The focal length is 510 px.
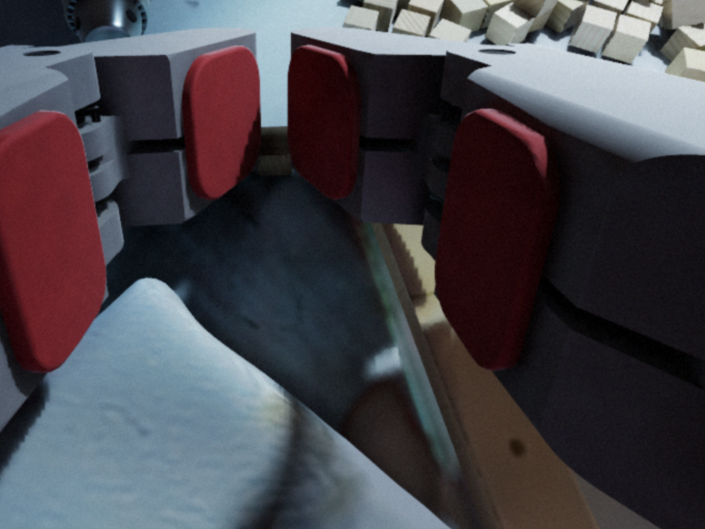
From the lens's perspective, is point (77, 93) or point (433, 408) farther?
point (433, 408)

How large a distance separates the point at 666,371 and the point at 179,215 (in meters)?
0.083

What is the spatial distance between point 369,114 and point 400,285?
0.159ft

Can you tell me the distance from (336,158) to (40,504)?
8.1 cm

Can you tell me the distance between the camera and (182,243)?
0.132m

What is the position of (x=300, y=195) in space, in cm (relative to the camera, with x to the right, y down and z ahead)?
(-1.5, -2.0, 14.3)

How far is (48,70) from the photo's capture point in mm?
62

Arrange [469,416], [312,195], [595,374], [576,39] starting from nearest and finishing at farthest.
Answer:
[595,374] < [469,416] < [312,195] < [576,39]

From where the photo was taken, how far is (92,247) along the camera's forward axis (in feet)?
0.224

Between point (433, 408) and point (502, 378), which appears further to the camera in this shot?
point (433, 408)

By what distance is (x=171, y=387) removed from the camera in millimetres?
89

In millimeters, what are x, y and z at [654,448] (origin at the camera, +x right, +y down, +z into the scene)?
(28, 17, 54)

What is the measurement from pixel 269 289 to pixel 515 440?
6.3 cm

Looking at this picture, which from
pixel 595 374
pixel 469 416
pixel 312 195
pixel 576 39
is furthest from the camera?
pixel 576 39

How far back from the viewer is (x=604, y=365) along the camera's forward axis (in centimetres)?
5.4

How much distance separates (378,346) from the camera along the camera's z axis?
0.127 meters

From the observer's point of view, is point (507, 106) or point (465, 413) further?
point (465, 413)

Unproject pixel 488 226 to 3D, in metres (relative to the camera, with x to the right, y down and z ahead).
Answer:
(0.016, -0.005, 0.063)

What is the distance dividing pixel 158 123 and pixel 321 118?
0.113ft

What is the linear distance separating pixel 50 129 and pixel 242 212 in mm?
84

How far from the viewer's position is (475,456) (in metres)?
0.111

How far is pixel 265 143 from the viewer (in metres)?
0.136

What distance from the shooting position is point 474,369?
0.391 feet
